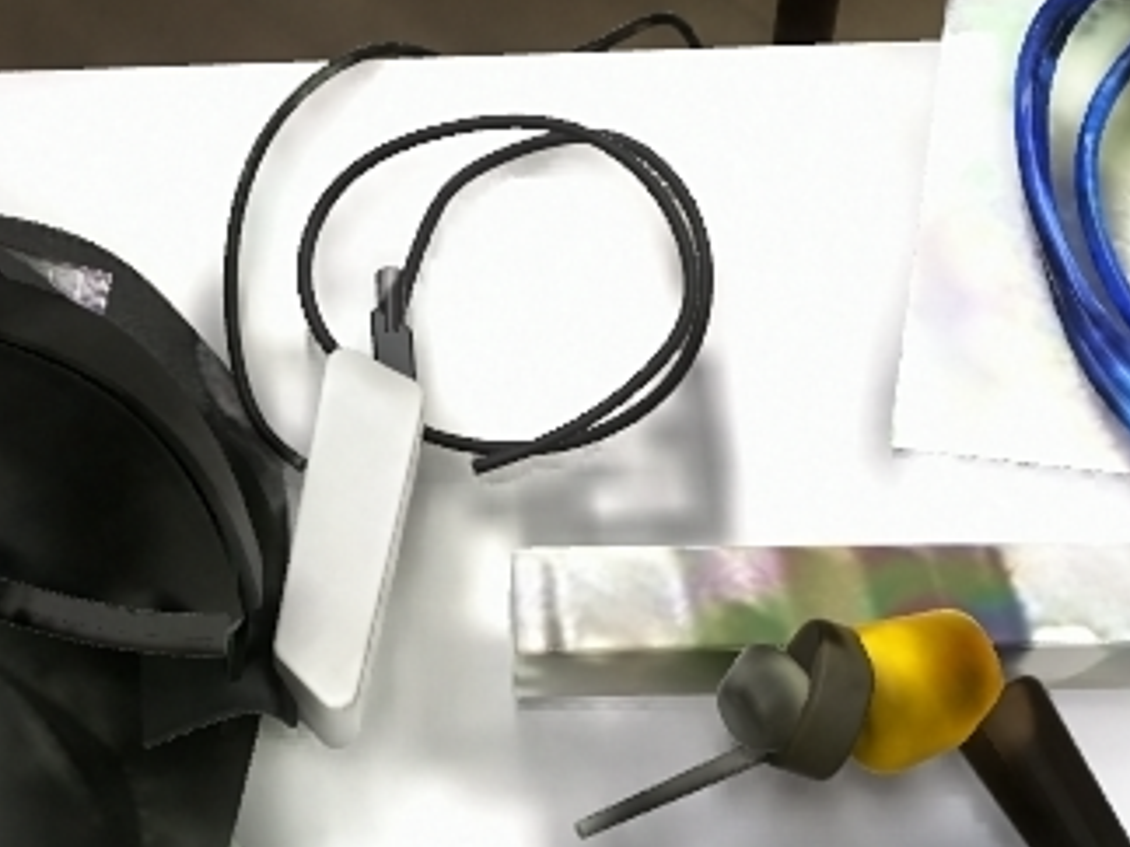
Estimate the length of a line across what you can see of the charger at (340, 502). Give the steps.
Physical size ≈ 2.6 cm
Edge pixels: (301, 495), (405, 515)
Size in the image = √((405 - 301)² + (515 - 495)²) = 106 px
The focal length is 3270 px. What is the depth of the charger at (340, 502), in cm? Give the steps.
Distance from the camera = focal length · physical size / size in the image = 3270 · 2.6 / 106 = 80.2 cm
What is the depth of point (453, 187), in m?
0.861
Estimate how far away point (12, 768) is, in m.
0.783
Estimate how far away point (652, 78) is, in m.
0.889
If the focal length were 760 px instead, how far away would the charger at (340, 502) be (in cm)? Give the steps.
Distance from the camera = focal length · physical size / size in the image = 760 · 2.6 / 106 = 18.6 cm
